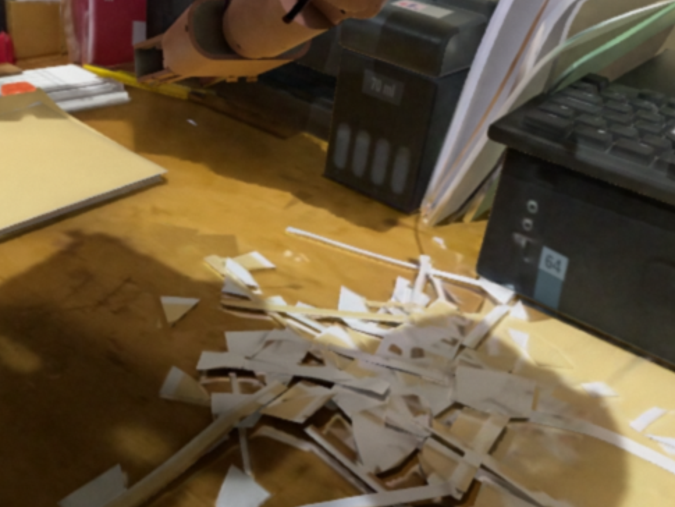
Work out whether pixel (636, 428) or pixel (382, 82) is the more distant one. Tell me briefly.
Pixel (382, 82), by depth.
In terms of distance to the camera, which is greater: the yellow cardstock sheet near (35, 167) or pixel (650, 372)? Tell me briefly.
The yellow cardstock sheet near (35, 167) is the more distant one.
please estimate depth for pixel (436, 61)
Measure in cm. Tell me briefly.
I'd say 49.4 cm.
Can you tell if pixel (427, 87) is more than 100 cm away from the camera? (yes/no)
No
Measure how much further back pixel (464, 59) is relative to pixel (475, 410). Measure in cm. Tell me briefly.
Looks like 15.2 cm.
